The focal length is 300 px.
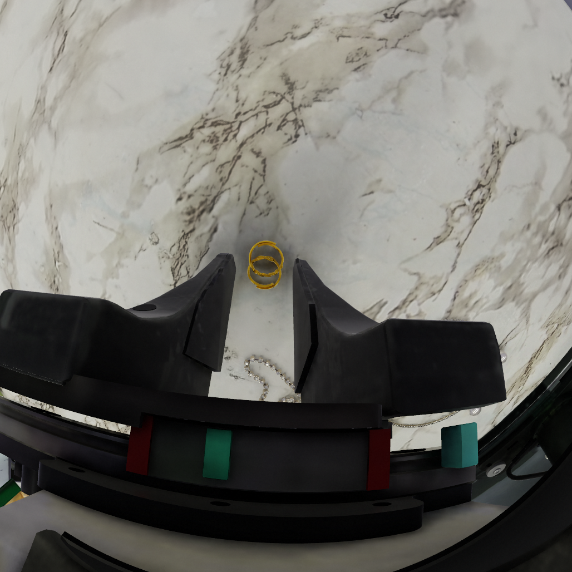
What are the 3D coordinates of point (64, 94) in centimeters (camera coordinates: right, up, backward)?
(-13.4, 12.0, -12.3)

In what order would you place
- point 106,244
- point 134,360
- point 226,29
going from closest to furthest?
point 134,360, point 226,29, point 106,244

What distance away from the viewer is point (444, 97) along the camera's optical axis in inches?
5.06

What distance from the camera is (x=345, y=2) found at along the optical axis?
0.356 ft

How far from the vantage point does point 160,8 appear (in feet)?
0.351

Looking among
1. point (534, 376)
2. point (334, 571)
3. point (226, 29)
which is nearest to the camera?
point (334, 571)

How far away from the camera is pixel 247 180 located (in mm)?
150

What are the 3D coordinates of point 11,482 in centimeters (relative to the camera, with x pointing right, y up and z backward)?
(-39.7, -29.6, -24.0)

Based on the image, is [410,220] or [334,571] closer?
[334,571]

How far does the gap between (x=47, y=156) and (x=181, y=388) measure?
0.177m

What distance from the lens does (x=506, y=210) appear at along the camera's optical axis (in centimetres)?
15.2

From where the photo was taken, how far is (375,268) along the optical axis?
0.553 feet

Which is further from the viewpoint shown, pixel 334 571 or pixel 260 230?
pixel 260 230

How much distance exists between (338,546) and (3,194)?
0.264 metres

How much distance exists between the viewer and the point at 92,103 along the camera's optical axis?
12.8cm

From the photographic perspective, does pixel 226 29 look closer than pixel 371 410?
No

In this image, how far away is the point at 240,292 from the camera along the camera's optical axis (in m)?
0.175

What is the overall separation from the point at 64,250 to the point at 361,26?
228 millimetres

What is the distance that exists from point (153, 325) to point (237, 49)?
0.476 feet

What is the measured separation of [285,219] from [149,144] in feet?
0.285

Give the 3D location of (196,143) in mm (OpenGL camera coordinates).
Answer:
(-46, 75, -141)

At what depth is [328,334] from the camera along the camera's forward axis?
7.4cm

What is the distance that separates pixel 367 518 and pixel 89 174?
0.197m
